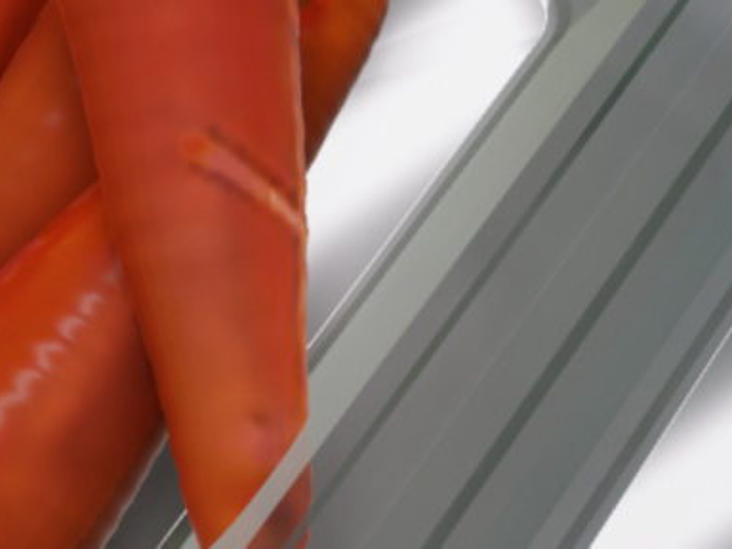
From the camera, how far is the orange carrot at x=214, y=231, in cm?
24.8 cm.

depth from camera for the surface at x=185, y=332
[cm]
24.9 cm.

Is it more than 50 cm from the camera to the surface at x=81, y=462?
No.

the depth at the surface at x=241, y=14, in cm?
25.2 cm.

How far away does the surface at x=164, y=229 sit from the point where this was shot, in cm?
24.9 cm.

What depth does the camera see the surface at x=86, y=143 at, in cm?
27.7 cm.

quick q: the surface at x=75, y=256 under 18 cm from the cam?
No.

